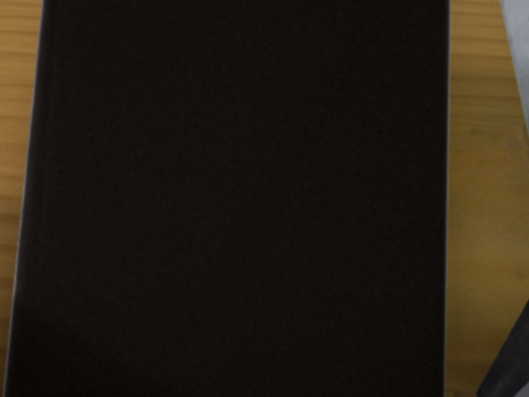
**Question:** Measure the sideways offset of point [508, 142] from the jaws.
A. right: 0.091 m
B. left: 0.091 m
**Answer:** A.

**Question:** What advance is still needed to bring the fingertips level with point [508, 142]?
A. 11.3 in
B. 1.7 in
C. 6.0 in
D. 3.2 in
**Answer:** B.

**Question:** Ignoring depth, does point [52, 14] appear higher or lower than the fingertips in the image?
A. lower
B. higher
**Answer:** B.

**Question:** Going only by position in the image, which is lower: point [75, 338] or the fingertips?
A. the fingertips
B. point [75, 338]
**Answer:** B.

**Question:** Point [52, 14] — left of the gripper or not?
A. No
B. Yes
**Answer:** B.

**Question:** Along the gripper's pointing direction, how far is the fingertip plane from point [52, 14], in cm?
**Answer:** 1.3 cm

